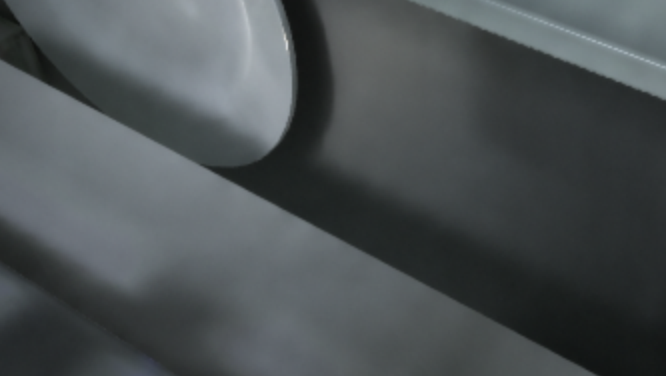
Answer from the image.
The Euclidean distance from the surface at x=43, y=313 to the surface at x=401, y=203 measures 19.9 cm.
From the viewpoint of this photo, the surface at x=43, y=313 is 26.0 cm away.
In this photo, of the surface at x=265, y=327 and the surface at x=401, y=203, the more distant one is the surface at x=401, y=203.
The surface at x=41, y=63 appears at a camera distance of 55.8 cm.
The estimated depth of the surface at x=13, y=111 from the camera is 34.7 cm.
